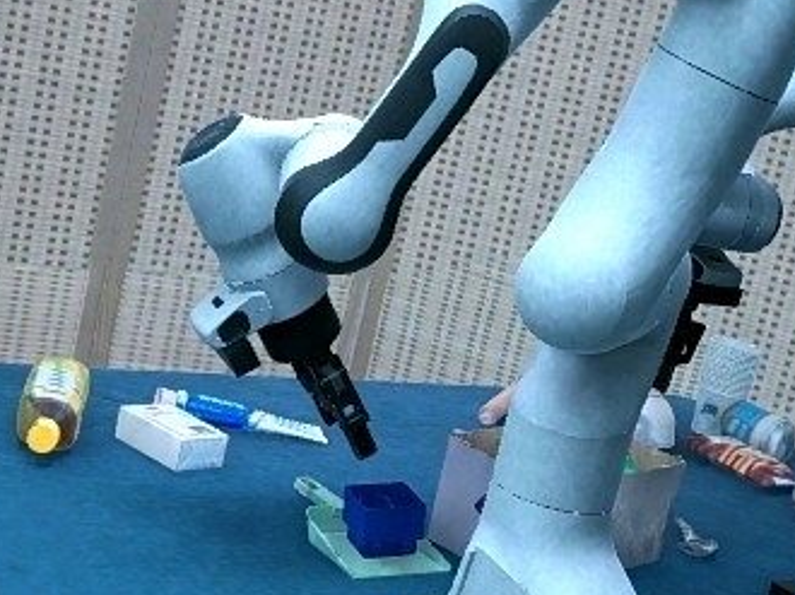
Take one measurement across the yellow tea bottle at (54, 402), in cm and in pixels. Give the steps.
Actual size ≈ 6.3 cm
Edge pixels: (21, 395), (81, 409)
Size in the image = √((81 − 21)² + (409 − 395)²) = 62 px
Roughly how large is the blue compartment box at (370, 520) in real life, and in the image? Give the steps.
Actual size ≈ 8.5 cm
Edge pixels: (342, 520), (424, 520)
Size in the image = 424 − 342 = 82 px
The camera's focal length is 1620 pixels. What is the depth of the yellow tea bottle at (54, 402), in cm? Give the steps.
Depth = focal length × actual size / size in the image = 1620 × 6.3 / 62 = 164.6 cm
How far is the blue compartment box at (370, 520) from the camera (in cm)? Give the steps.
Depth = focal length × actual size / size in the image = 1620 × 8.5 / 82 = 167.9 cm
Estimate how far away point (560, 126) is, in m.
2.823
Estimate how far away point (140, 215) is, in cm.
265.8
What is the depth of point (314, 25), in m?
2.695
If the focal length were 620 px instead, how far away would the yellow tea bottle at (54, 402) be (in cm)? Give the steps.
Depth = focal length × actual size / size in the image = 620 × 6.3 / 62 = 63.0 cm
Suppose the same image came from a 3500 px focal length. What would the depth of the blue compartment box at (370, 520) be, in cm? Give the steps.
Depth = focal length × actual size / size in the image = 3500 × 8.5 / 82 = 362.8 cm
